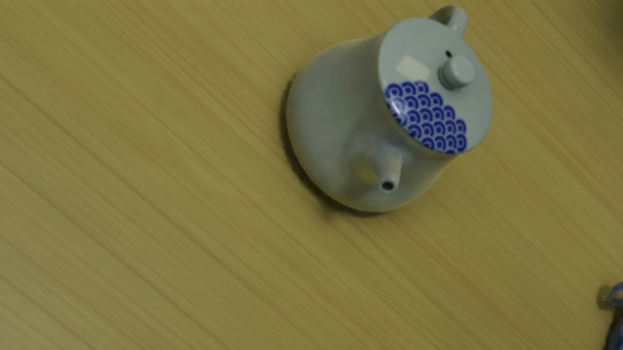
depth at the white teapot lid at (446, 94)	29 cm
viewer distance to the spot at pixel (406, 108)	28 cm
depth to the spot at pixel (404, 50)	29 cm
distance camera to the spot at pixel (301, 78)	33 cm
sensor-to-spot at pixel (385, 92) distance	28 cm
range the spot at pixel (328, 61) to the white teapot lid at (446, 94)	6 cm
